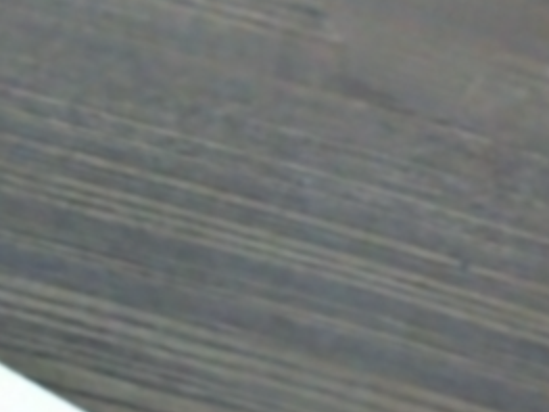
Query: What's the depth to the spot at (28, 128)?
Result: Approx. 88.8cm
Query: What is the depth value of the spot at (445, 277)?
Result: Approx. 87.7cm
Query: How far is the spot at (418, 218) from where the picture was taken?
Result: Approx. 88.1cm
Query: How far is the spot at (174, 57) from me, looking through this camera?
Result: Approx. 89.4cm
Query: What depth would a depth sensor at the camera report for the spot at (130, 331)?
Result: Approx. 87.2cm
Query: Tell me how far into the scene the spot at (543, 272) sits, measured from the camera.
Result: Approx. 87.7cm
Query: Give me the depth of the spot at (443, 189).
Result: Approx. 88.4cm
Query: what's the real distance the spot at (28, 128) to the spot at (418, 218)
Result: Approx. 7.0cm
